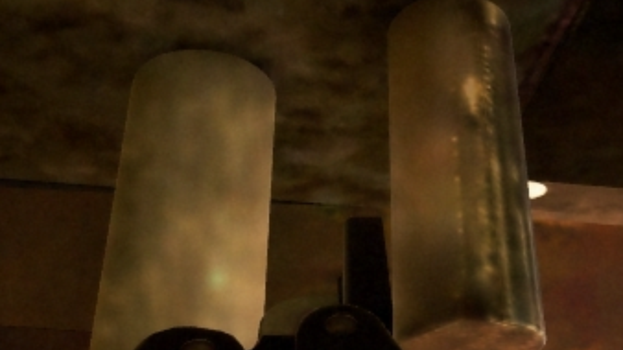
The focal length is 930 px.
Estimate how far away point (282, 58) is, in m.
0.237
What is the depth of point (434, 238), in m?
0.181
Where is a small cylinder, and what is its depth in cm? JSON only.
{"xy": [487, 240], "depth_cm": 17.9}
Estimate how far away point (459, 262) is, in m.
0.176
